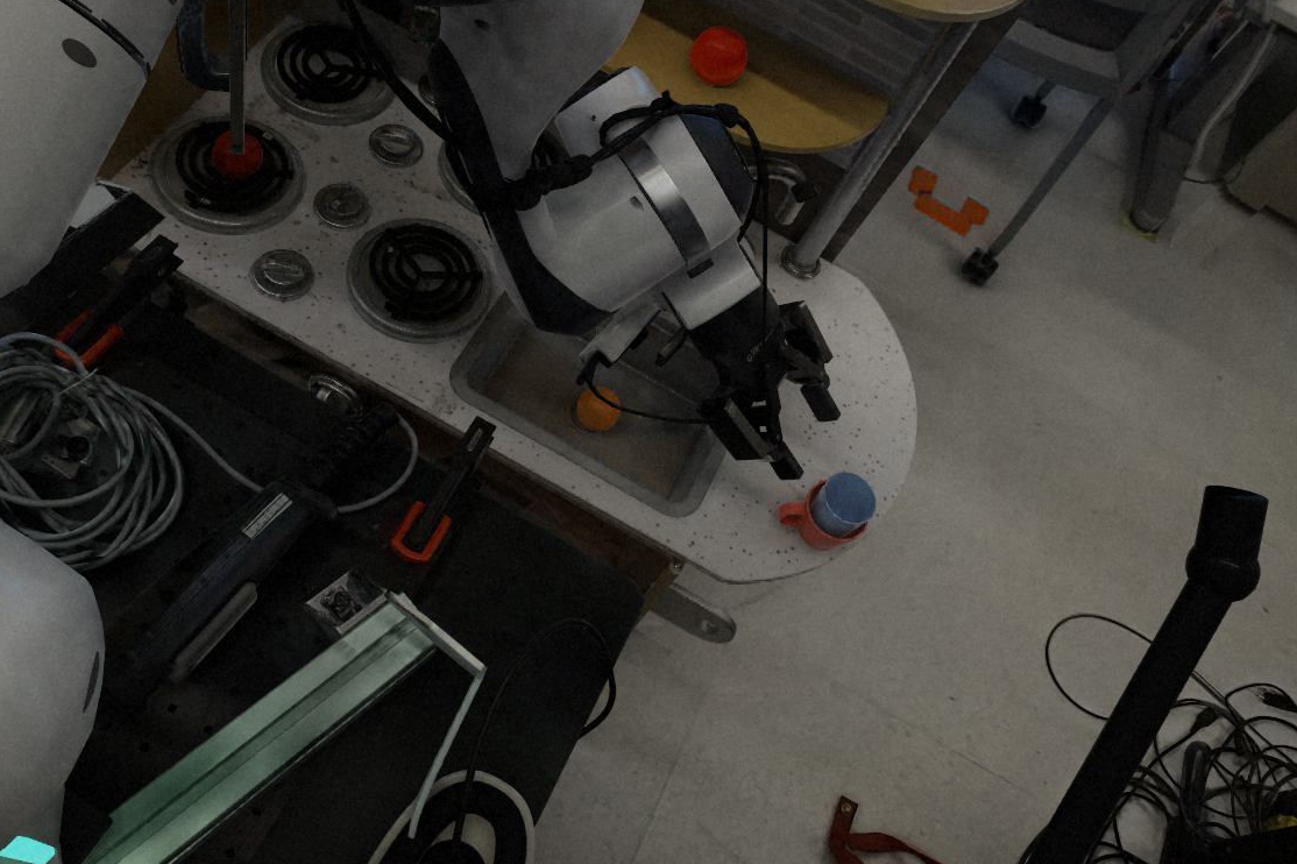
How far apart, point to point, are the red ball at <713, 59> and the blue cup at <840, 507> in cm? Return JSON.
=> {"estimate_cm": 41.0}
Teleop here, how wide is the red ball at <713, 59> so I can set the jaws in cm? Return JSON.
=> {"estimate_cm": 4.7}
Which is nearest the camera out of the grey cable and the blue cup at <840, 507>? Return JSON.
=> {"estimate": "grey cable"}
